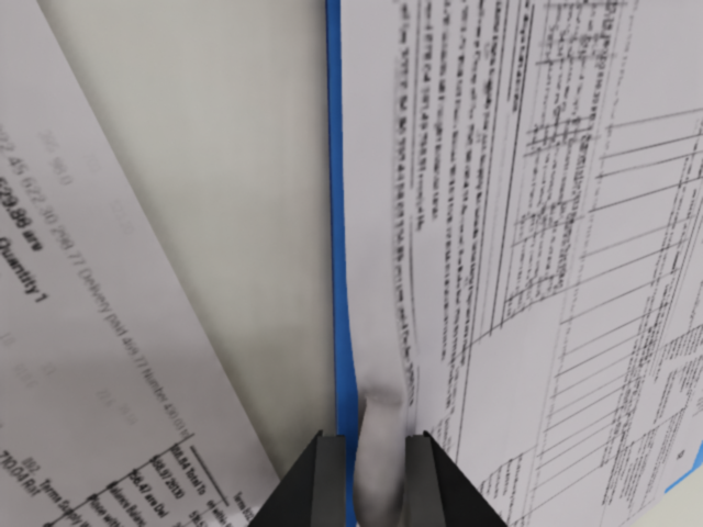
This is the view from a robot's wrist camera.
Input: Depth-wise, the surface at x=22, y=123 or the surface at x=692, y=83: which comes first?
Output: The surface at x=22, y=123
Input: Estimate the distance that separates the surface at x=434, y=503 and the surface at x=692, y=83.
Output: 0.137 m
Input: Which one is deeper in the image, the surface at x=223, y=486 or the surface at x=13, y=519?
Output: The surface at x=223, y=486
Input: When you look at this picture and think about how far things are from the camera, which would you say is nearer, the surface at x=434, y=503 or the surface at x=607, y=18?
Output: The surface at x=434, y=503
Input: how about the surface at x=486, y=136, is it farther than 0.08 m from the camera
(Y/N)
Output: Y
